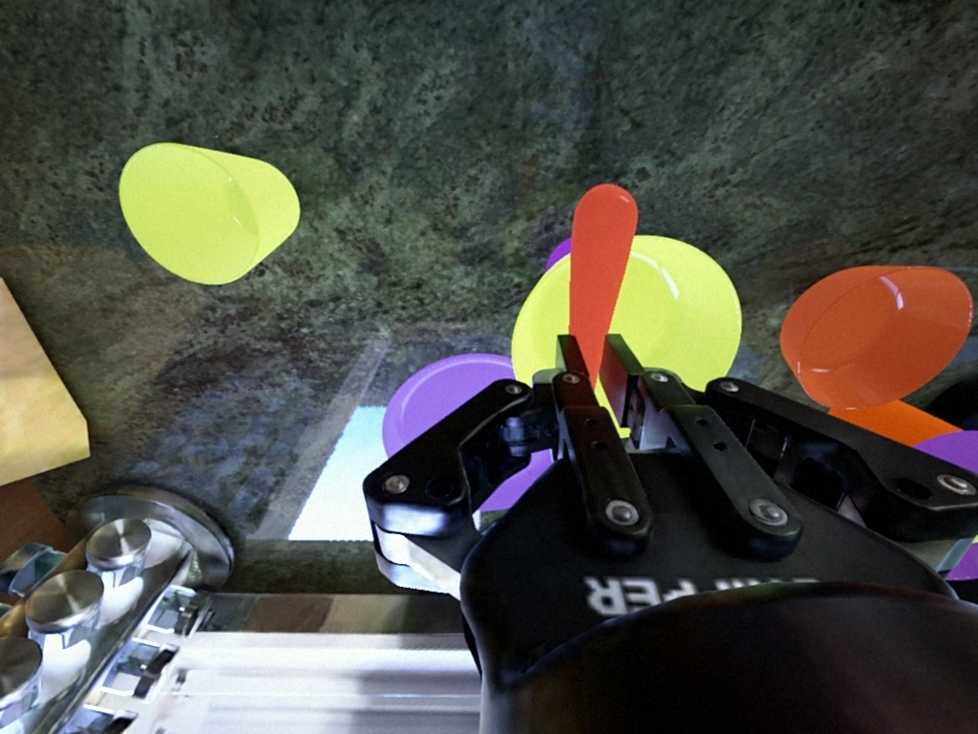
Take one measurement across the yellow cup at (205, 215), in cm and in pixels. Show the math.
Real span ≈ 7.8 cm
Opposite edges: (193, 280), (218, 152)
Span in pixels = √((218 − 193)² + (280 − 152)²) = 130 px
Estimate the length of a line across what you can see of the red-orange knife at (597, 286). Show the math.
Real span ≈ 2.0 cm
Opposite edges: (569, 281), (619, 291)
Span in pixels = √((619 − 569)² + (291 − 281)²) = 51 px
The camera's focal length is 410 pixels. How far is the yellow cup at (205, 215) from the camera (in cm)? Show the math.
Depth = focal length × real span / span in pixels = 410 × 7.8 / 130 = 24.6 cm
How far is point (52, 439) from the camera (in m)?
0.374
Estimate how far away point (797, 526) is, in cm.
6.9
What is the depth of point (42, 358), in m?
0.368
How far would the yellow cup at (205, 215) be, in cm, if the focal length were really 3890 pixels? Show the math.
Depth = focal length × real span / span in pixels = 3890 × 7.8 / 130 = 233.4 cm
